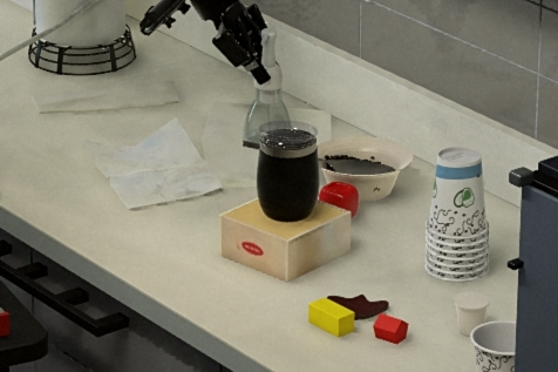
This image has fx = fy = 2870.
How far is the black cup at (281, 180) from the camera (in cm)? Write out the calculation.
Physical span ~ 8.6 cm
Opposite edges: (257, 180), (320, 180)
Apparent span = 320 - 257 = 63 px
Distance = focal length * physical span / apparent span = 2870 * 8.6 / 63 = 391.8 cm
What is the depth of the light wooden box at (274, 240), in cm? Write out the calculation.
Physical span ~ 18.2 cm
Opposite edges: (219, 239), (350, 242)
Apparent span = sqrt((350 - 219)**2 + (242 - 239)**2) = 131 px
Distance = focal length * physical span / apparent span = 2870 * 18.2 / 131 = 398.7 cm
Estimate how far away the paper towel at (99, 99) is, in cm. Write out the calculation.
Physical span ~ 22.5 cm
Opposite edges: (36, 107), (176, 91)
Apparent span = sqrt((176 - 36)**2 + (107 - 91)**2) = 141 px
Distance = focal length * physical span / apparent span = 2870 * 22.5 / 141 = 458.0 cm
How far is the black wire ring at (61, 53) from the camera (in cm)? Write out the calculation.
Physical span ~ 17.0 cm
Opposite edges: (31, 64), (134, 45)
Apparent span = sqrt((134 - 31)**2 + (64 - 45)**2) = 105 px
Distance = focal length * physical span / apparent span = 2870 * 17.0 / 105 = 464.7 cm
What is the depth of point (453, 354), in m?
3.712
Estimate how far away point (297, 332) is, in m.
3.763
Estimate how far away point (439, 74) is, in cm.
425.9
